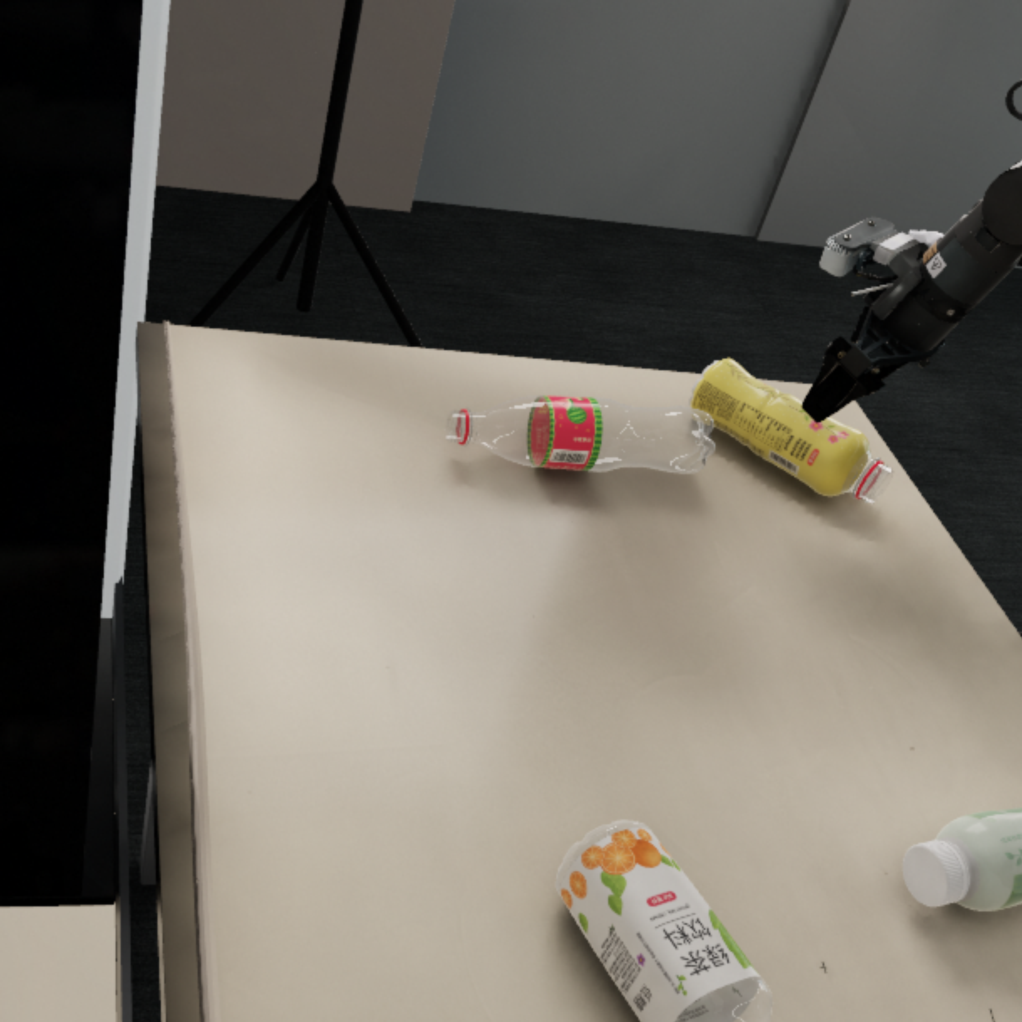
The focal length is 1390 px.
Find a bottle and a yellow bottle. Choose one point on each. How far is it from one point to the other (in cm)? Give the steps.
Bottle: pixel (707, 996), depth ≈ 74.8 cm
Yellow bottle: pixel (845, 463), depth ≈ 121.4 cm
Offset in the image plane ≈ 40.4 cm
Depth offset = 121.4 - 74.8 = 46.6 cm
Straight-line distance = √(offset in the image plane² + depth offset²) = √(40.4² + 46.6²) = 61.7 cm
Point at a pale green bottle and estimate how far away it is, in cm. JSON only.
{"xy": [992, 867], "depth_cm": 87.2}
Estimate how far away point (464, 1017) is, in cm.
77.9
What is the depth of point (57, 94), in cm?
102.7
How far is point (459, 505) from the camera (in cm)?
114.3
